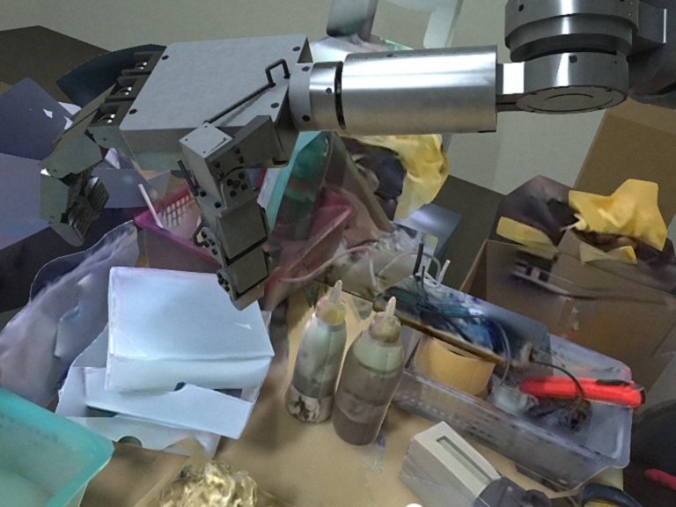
Question: How far apart, point to point, are the pale blue box at (182, 308) and the squeeze bottle at (318, 405), in inches? Return JSON.
Answer: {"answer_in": 6.5}

Question: How do the squeeze bottle at (318, 405) and the yellow rag at (627, 212) compare, which is closer to the camera? Return JSON.
Answer: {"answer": "squeeze bottle"}

Question: Would you say the spot at (326, 303) lies more than 52 in from where the camera is? Return JSON.
Answer: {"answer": false}

Question: Check whether the distance from the camera to the pale blue box at (182, 308) is below 40 in. Return JSON.
Answer: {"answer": true}

Question: Figure out the depth difference between the spot at (151, 207) and the closer spot at (105, 256)
I need it in inches. Return JSON.
Answer: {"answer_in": 7.2}

Question: Give an estimate of the distance between the yellow rag at (627, 212) and the spot at (105, 256). I need it in inches. Return JSON.
Answer: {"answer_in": 57.3}

